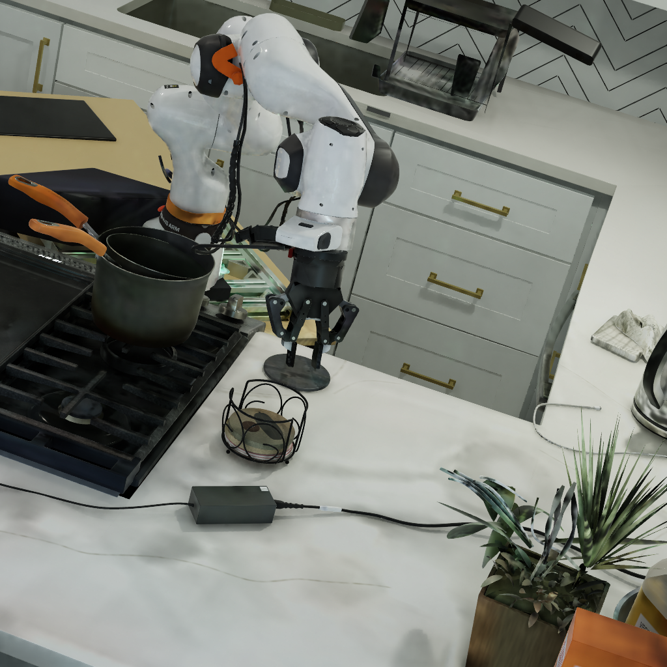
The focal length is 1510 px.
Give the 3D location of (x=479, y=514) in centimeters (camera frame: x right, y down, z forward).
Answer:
(21.4, 26.7, 222.3)

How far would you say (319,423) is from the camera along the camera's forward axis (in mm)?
2348

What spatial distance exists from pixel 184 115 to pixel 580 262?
4.557 ft

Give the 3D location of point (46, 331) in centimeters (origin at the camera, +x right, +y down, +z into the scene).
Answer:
(-44.9, -0.3, 236.4)

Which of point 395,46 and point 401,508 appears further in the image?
point 395,46

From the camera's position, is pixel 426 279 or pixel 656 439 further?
pixel 426 279

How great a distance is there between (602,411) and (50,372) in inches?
37.23

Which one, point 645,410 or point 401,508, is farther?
point 645,410

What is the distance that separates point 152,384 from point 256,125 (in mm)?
649

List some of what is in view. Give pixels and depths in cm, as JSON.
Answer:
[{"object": "black power adapter", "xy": [234, 497], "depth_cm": 205.4}, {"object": "flat black panel", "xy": [86, 123], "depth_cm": 371.6}, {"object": "wire basket", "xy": [234, 406], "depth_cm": 216.7}, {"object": "potted green plant", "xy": [512, 595], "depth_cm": 180.6}, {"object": "dark pot", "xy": [139, 306], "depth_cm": 231.6}, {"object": "cast iron grate", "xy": [61, 325], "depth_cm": 237.3}]

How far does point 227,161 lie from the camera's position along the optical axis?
3964 millimetres

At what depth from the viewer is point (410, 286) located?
3960 millimetres

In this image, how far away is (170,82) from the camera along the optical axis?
392.4 cm

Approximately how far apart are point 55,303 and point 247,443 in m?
0.459

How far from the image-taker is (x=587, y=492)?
1.858 m

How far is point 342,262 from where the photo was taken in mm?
2156

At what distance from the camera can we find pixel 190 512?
6.745 ft

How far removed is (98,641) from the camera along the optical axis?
5.843ft
